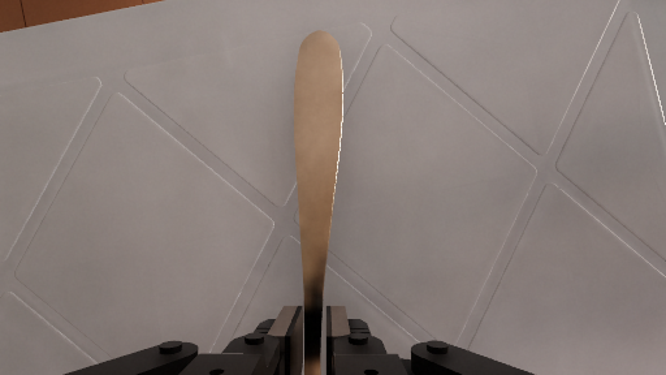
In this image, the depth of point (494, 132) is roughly 200 millimetres.
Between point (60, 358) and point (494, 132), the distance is 247 millimetres.
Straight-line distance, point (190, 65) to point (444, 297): 176 millimetres.
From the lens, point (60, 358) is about 186 millimetres away.
